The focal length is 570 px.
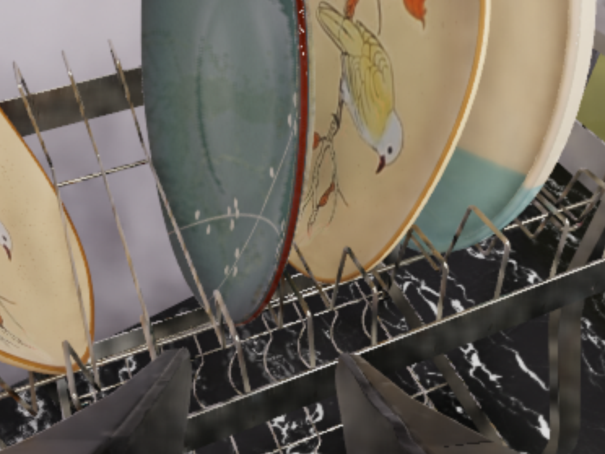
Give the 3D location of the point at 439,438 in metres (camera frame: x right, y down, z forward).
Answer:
(0.021, 0.032, 0.087)

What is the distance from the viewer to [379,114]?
0.27 metres

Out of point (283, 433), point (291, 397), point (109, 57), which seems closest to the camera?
point (291, 397)

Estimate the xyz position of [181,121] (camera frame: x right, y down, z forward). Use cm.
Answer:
(-7.3, -6.2, 34.1)

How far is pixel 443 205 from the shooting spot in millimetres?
300

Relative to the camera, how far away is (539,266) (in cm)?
73.0

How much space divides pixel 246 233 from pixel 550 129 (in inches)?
5.38

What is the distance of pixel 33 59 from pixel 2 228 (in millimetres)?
199

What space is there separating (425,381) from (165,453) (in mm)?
548

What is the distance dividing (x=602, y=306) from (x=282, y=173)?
1.931 ft

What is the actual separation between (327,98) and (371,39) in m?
0.04

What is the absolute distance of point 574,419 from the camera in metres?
0.43

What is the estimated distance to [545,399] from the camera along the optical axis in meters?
0.61

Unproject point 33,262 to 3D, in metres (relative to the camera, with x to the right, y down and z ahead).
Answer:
(-0.143, 0.019, 0.296)

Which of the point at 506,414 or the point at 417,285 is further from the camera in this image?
the point at 417,285

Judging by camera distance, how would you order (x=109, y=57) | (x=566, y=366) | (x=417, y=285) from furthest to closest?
(x=417, y=285)
(x=109, y=57)
(x=566, y=366)

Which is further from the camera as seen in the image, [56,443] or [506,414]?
[506,414]

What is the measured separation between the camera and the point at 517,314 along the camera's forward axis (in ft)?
0.87

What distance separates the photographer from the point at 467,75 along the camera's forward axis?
0.682 ft

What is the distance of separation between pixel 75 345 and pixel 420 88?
0.20 metres

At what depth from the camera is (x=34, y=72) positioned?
0.44m

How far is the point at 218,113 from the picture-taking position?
0.30 metres

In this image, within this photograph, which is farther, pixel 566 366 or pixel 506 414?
pixel 506 414
